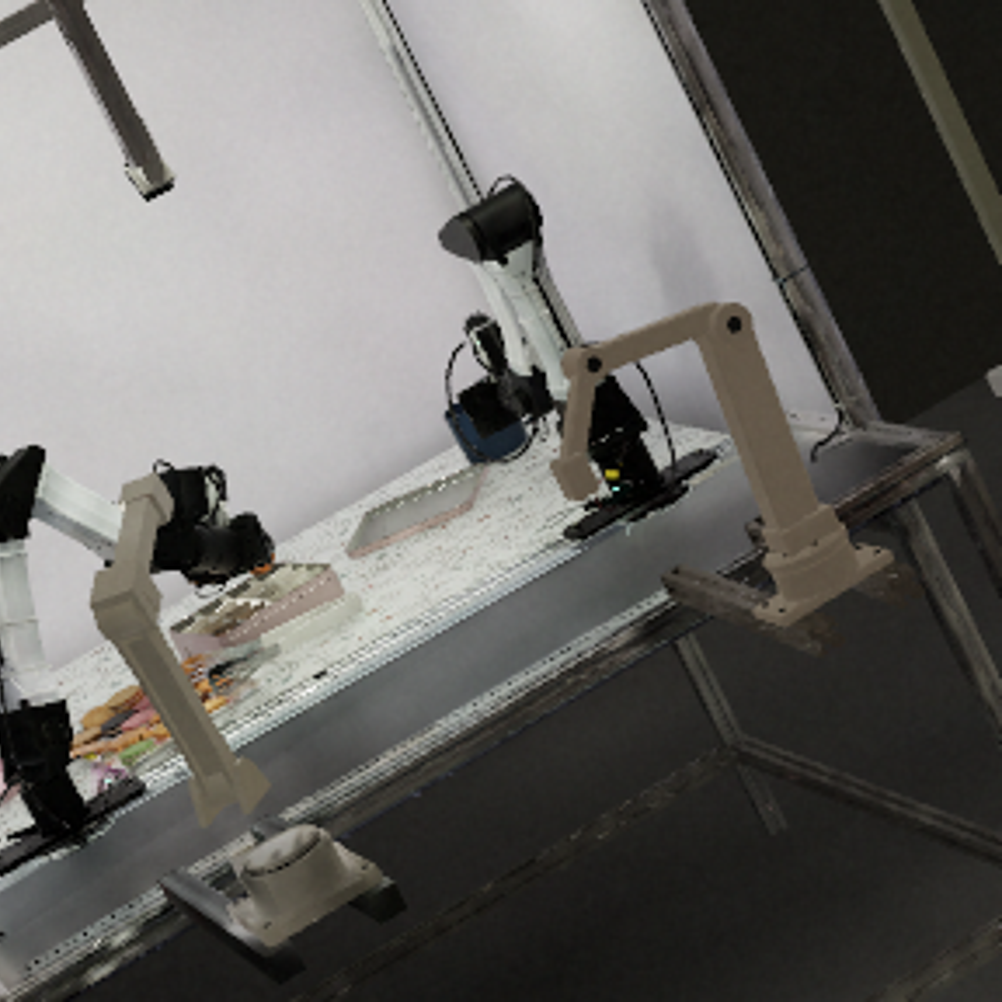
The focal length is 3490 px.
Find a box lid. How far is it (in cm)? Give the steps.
Position in the image: (412, 516)
Edges: (348, 540), (482, 483)
Size in pixels = √((482 − 348)² + (540 − 483)²) = 146 px
Actual size ≈ 19.5 cm
Depth = focal length × actual size ÷ size in pixels = 3490 × 19.5 ÷ 146 = 466.1 cm
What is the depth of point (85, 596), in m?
4.87
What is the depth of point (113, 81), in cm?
373.6
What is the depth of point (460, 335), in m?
4.96
